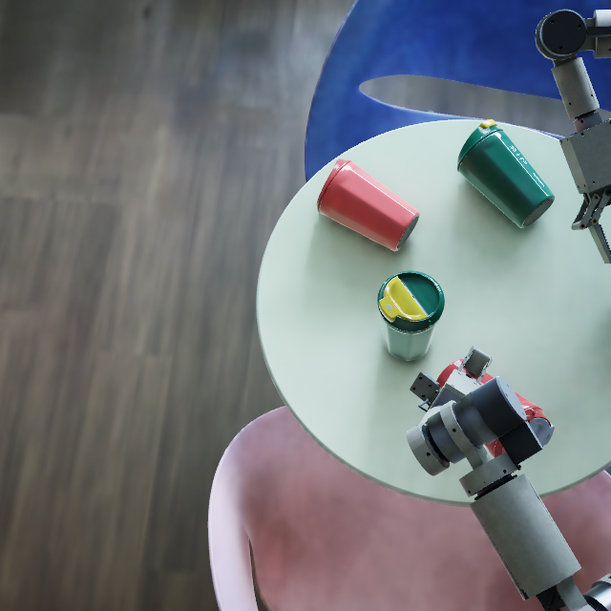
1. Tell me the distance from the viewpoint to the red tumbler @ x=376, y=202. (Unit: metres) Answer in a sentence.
Relative to the camera, the red tumbler @ x=376, y=202 sits at a depth of 1.79 m.
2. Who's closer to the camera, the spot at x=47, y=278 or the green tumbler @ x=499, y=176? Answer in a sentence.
Comparing the spot at x=47, y=278 and the green tumbler @ x=499, y=176, the smaller distance from the camera belongs to the green tumbler @ x=499, y=176.
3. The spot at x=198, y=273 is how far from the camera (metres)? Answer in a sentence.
Seen from the camera, the spot at x=198, y=273 lies at a depth of 2.61 m.
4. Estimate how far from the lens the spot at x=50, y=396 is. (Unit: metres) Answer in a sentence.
The spot at x=50, y=396 is at a depth of 2.50 m.
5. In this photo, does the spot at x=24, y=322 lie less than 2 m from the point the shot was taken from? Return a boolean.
False
